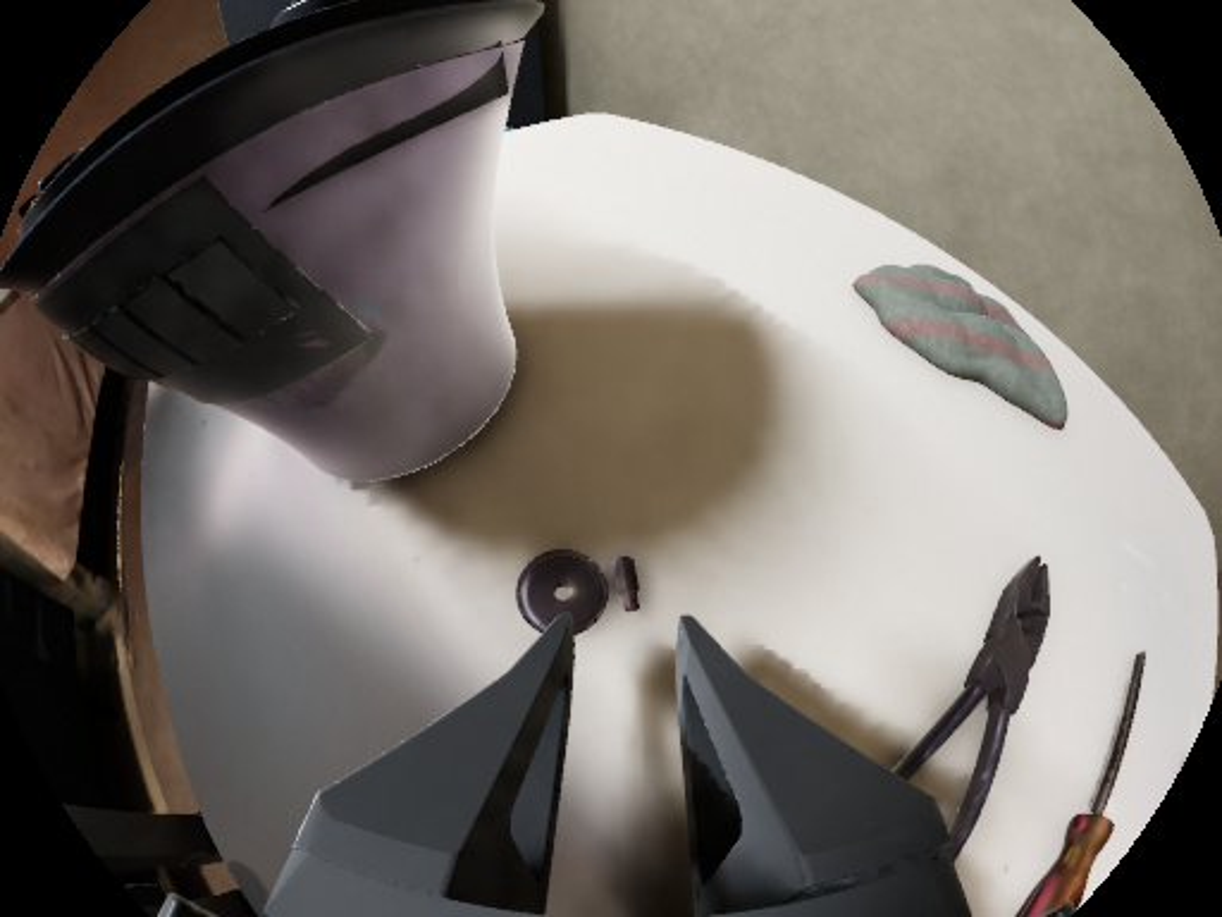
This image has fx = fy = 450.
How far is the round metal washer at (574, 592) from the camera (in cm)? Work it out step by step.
Physical size ≈ 3.1 cm
Opposite edges: (515, 592), (608, 592)
Apparent size = 608 − 515 = 93 px
Distance from the camera = focal length × physical size ÷ apparent size = 450 × 3.1 ÷ 93 = 15.0 cm
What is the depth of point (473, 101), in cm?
6.9
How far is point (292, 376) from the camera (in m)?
0.087
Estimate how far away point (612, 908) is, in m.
0.085
